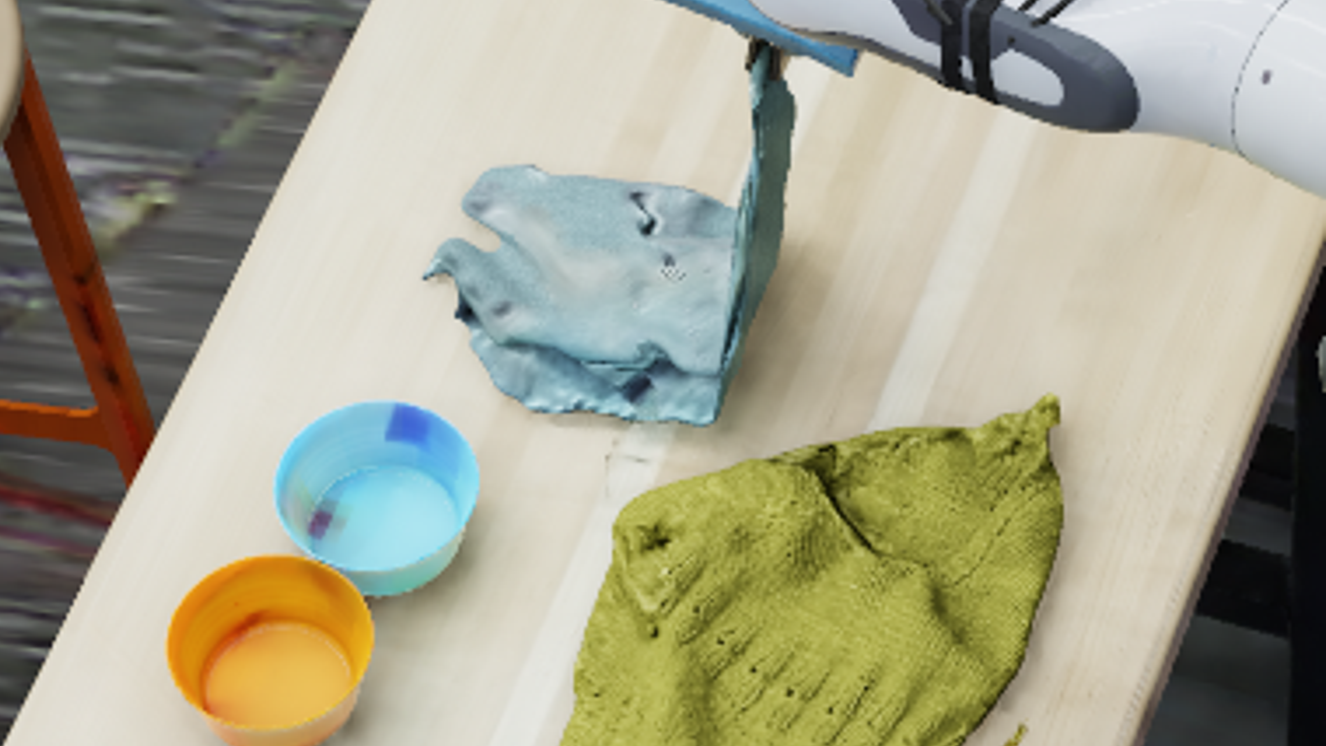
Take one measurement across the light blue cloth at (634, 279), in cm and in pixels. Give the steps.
Real span: about 20.3 cm
Edge pixels: (472, 353), (783, 213)
Span in pixels = sqrt((783 - 472)^2 + (353 - 213)^2) = 341 px
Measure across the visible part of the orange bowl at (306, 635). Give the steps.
Real span: about 11.4 cm
Edge pixels: (172, 620), (359, 682)
Span in pixels = sqrt((359 - 172)^2 + (682 - 620)^2) = 197 px
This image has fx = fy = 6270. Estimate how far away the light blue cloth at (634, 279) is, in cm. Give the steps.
Distance from the camera = focal length * real span / span in pixels = 6270 * 20.3 / 341 = 373.3 cm
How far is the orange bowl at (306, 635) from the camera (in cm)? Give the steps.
Distance from the camera = focal length * real span / span in pixels = 6270 * 11.4 / 197 = 362.8 cm
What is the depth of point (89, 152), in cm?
502.8
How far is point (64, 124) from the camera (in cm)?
504.8
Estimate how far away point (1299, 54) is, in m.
3.048
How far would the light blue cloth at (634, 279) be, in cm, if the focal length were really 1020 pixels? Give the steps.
Distance from the camera = focal length * real span / span in pixels = 1020 * 20.3 / 341 = 60.7 cm
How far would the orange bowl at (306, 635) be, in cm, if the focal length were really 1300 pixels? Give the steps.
Distance from the camera = focal length * real span / span in pixels = 1300 * 11.4 / 197 = 75.2 cm
